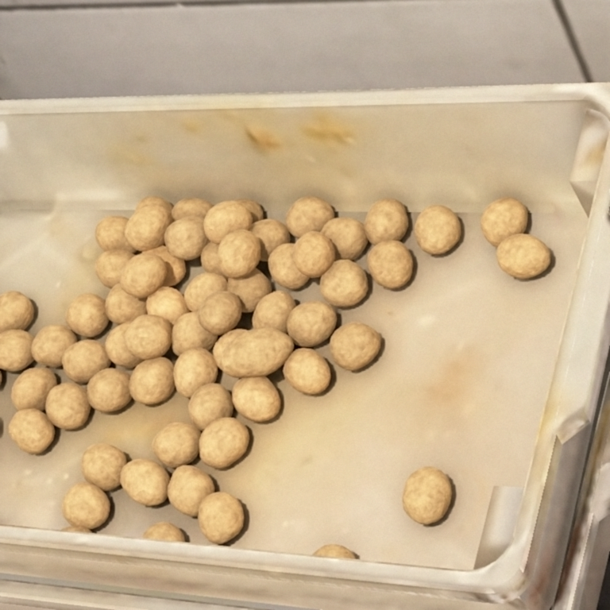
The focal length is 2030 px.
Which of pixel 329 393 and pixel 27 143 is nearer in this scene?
pixel 329 393

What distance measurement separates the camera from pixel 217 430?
1190mm

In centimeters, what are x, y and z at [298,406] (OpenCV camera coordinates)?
(-0.4, 6.0, 120.8)

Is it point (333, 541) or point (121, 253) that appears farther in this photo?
point (121, 253)

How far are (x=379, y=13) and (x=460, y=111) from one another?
166 mm

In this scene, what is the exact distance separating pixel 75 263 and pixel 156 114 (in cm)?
13.4

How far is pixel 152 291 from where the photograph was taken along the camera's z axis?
49.56 inches

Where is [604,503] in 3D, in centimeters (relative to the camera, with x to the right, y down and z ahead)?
(15.9, 10.5, 107.8)

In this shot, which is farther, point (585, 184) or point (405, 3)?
point (405, 3)

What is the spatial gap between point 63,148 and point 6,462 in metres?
0.206

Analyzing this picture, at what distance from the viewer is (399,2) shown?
1292 millimetres

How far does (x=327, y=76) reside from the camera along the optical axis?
1.379 meters

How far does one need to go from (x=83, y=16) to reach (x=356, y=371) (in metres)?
0.365

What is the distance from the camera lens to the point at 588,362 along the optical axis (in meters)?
1.030

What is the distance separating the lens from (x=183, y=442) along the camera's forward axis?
1.199 m

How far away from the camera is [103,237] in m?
1.307

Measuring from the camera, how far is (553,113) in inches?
44.96

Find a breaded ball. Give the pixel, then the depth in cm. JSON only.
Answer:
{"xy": [437, 229], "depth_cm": 120.8}
